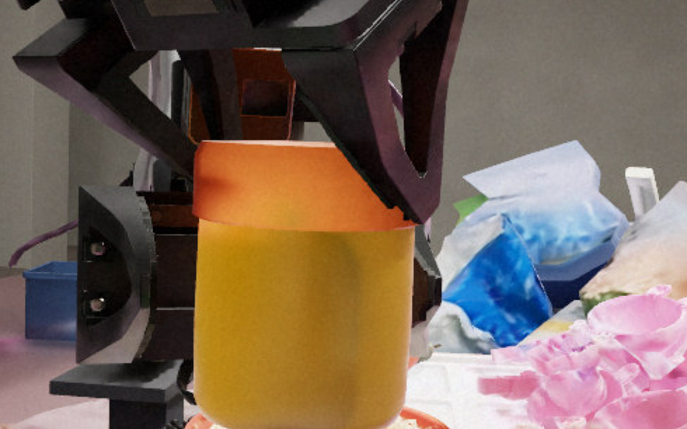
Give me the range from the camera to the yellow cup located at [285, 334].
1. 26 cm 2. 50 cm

1

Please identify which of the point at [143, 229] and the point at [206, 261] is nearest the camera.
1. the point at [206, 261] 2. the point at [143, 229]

1

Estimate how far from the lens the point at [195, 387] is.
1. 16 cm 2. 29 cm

2

